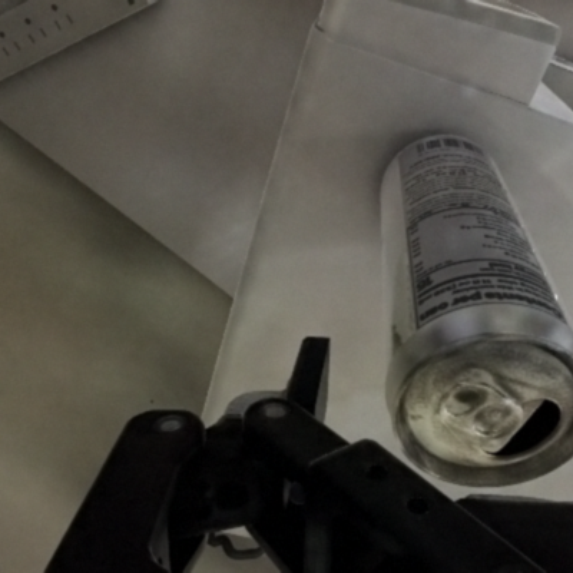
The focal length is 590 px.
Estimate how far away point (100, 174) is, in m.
0.614
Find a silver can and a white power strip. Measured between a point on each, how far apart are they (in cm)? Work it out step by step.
Silver can: at (461, 420), depth ≈ 15.3 cm
White power strip: at (68, 20), depth ≈ 50.7 cm
Gap across the image ≈ 38.5 cm
Depth gap = 50.7 - 15.3 = 35.4 cm
Distance = √(gap across the image² + depth gap²) = √(38.5² + 35.4²) = 52.3 cm
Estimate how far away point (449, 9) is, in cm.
24.4
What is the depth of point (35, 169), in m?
0.627
